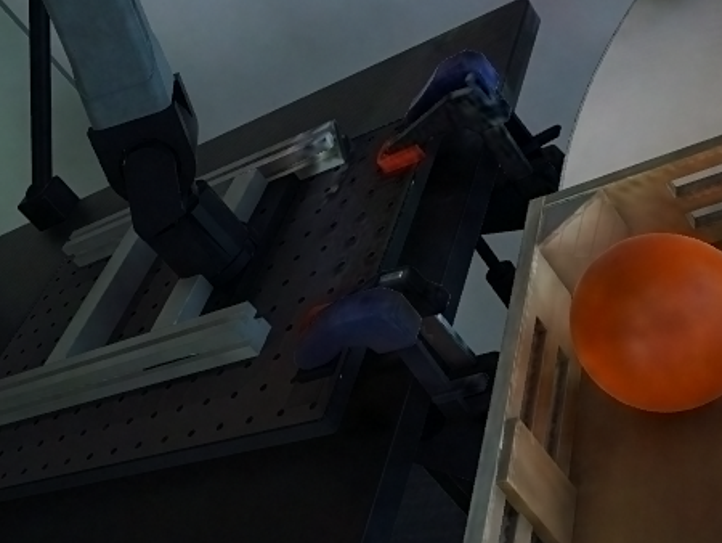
From the camera's point of view, which is nearer: the orange located at (x=648, y=288) or pixel (x=445, y=166)?
[a] pixel (x=445, y=166) [b] the orange located at (x=648, y=288)
[b] the orange located at (x=648, y=288)
Which is the closer of the two, pixel (x=527, y=426) or pixel (x=429, y=163)?
[a] pixel (x=527, y=426) [b] pixel (x=429, y=163)
[a] pixel (x=527, y=426)
Kindly provide the distance between the orange located at (x=648, y=288) and pixel (x=429, y=163).
[a] 38 centimetres [b] 19 centimetres [c] 9 centimetres
[a] 38 centimetres
Quick one: pixel (x=483, y=469) or pixel (x=650, y=50), which is farther out from the camera?
[a] pixel (x=483, y=469) [b] pixel (x=650, y=50)
[b] pixel (x=650, y=50)
Depth of pixel (x=92, y=508) from the viewer?
[a] 39 centimetres [b] 70 centimetres
[b] 70 centimetres
What depth does the camera see pixel (x=432, y=413) at?
[a] 38 centimetres [b] 106 centimetres [c] 23 centimetres [d] 64 centimetres
[d] 64 centimetres
how far between pixel (x=92, y=508) and pixel (x=650, y=50)
[a] 16 centimetres [b] 47 centimetres [c] 10 centimetres [d] 28 centimetres
[b] 47 centimetres
